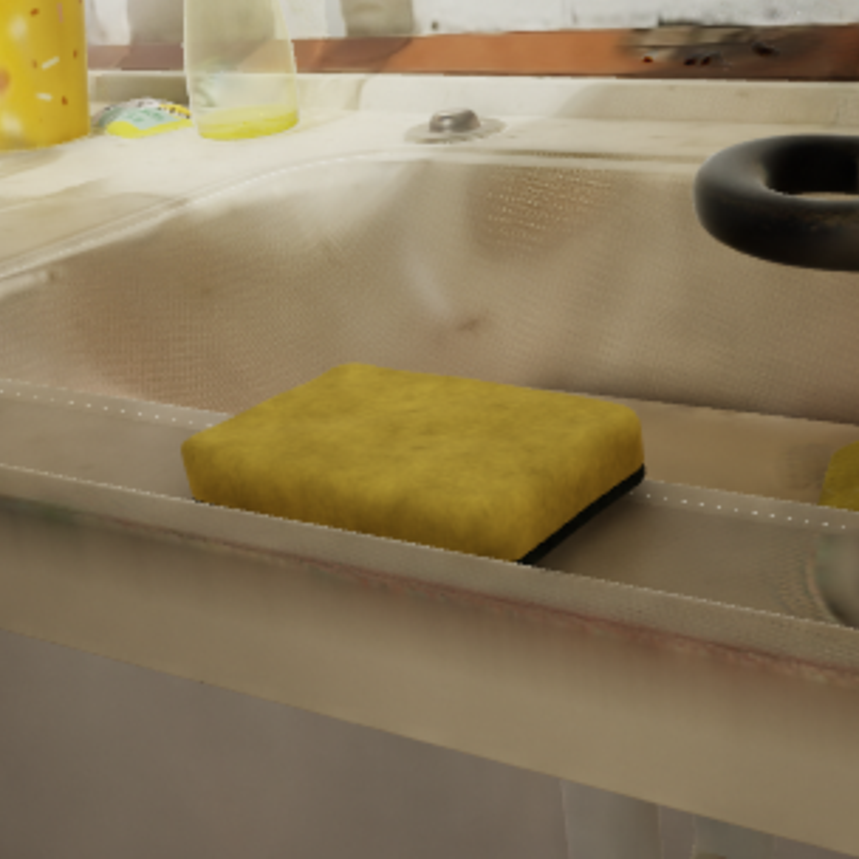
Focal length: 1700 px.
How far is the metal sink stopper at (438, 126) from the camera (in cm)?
90.3
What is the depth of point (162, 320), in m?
0.75
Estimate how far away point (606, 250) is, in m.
0.79
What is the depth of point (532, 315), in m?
0.81
